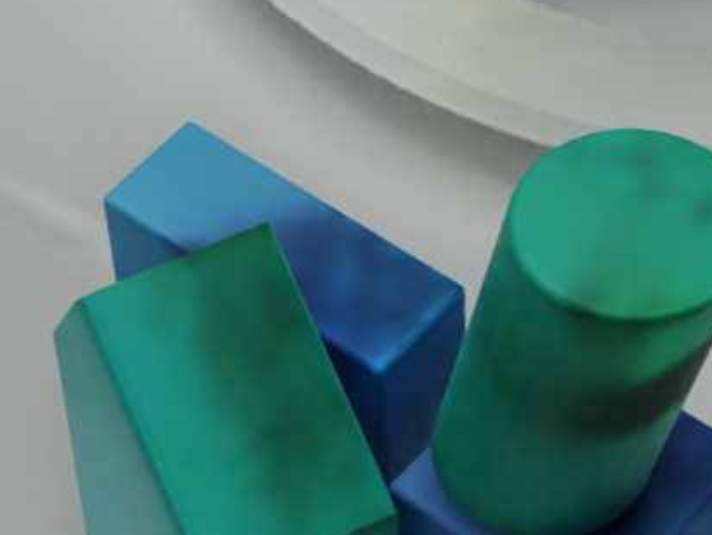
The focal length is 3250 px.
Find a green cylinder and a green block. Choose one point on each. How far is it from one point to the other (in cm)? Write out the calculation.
Green cylinder: pixel (579, 315), depth ≈ 34.0 cm
Green block: pixel (165, 403), depth ≈ 38.5 cm
Difference in the image plane ≈ 4.7 cm
Depth difference = 38.5 − 34.0 = 4.5 cm
Straight-line distance = √(difference in the image plane² + depth difference²) = √(4.7² + 4.5²) = 6.5 cm
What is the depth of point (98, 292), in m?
0.385
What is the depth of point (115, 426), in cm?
39.3
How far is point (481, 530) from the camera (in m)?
0.389
